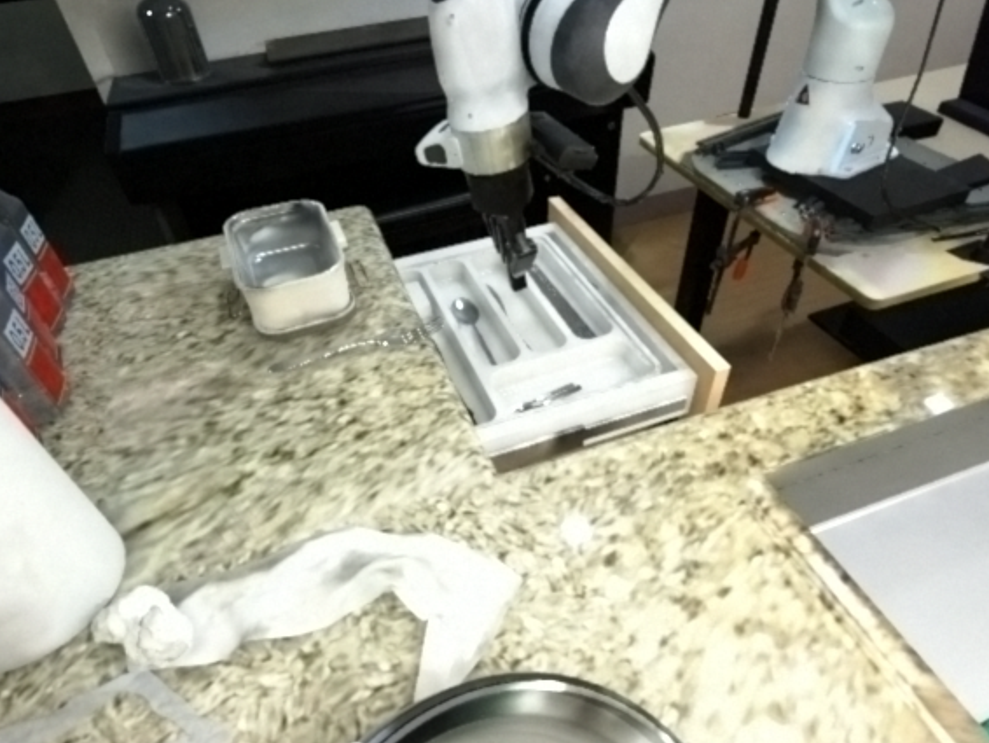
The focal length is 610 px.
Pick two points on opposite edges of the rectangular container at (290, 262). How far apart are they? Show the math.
Real size ≈ 12.0 cm
Opposite edges: (234, 277), (342, 249)
Apparent size = √((342 - 234)² + (277 - 249)²) = 112 px
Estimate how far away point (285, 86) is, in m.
1.567
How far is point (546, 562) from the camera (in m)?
0.488
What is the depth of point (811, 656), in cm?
42.6
